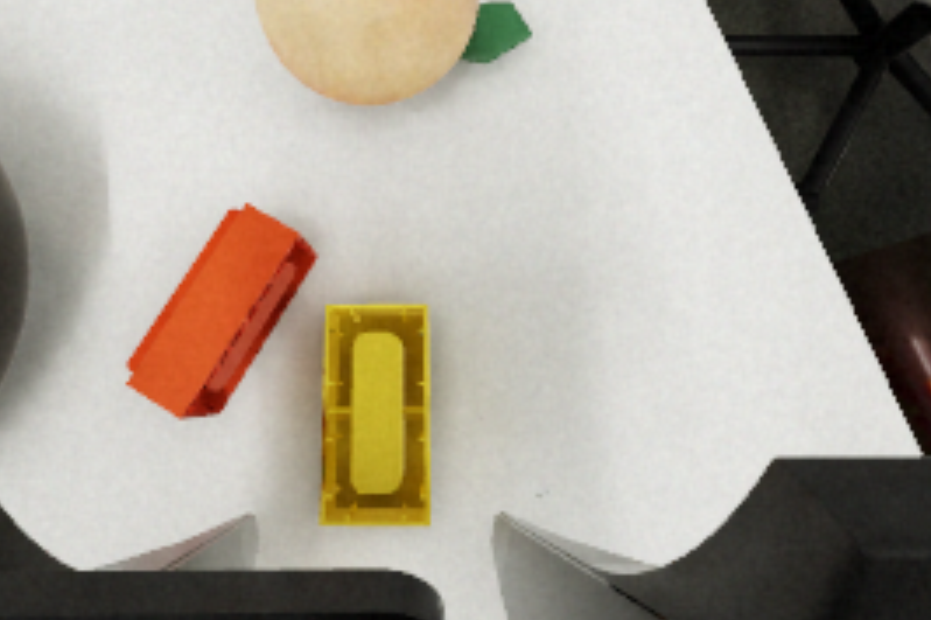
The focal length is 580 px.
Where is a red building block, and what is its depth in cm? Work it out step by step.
Location: (246, 264)
Edges: (161, 407), (282, 224)
Span in the image = √((282 − 161)² + (407 − 224)²) = 219 px
True span ≈ 6.2 cm
Depth = focal length × true span ÷ span in the image = 580 × 6.2 ÷ 219 = 16.4 cm
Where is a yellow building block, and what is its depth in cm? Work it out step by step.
Location: (386, 422)
Edges: (374, 304), (374, 525)
Span in the image = 525 − 304 = 221 px
True span ≈ 6.6 cm
Depth = focal length × true span ÷ span in the image = 580 × 6.6 ÷ 221 = 17.3 cm
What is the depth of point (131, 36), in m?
0.226
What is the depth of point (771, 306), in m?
0.195
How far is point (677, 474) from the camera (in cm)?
18.4
